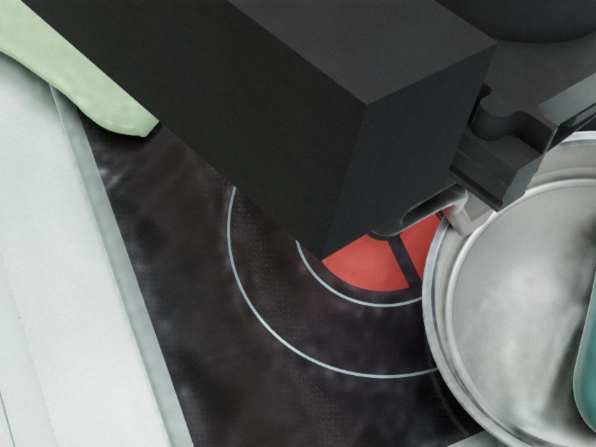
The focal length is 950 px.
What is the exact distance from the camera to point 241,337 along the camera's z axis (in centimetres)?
31.0

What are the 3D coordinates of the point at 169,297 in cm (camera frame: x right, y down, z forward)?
(-4.3, 2.5, 31.8)

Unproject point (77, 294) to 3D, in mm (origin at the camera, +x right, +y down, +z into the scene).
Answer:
(-76, 24, 328)

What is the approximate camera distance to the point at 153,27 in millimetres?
126

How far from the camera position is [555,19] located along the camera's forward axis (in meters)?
0.180

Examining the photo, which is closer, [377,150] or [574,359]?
[377,150]

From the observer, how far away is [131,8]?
128mm

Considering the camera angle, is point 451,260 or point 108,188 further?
point 108,188

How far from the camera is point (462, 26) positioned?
0.390 ft

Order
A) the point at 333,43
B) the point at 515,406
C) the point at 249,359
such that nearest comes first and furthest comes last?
the point at 333,43
the point at 515,406
the point at 249,359

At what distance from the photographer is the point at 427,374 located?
0.974 feet

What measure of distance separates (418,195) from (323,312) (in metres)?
0.181

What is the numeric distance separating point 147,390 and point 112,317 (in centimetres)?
2.8

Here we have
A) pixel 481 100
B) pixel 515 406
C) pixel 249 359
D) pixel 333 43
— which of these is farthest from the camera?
pixel 249 359

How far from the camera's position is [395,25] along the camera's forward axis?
0.116m

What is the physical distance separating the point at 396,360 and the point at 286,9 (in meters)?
0.201

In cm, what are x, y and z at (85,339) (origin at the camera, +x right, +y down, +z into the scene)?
(-7.2, 3.9, 32.2)

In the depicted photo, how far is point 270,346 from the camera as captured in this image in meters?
0.307

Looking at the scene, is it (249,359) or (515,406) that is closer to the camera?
(515,406)

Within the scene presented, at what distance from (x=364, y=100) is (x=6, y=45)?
28.2cm

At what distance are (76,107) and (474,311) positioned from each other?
162 millimetres

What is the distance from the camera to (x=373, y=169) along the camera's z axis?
0.375 feet

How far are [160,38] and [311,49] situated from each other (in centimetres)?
2.6
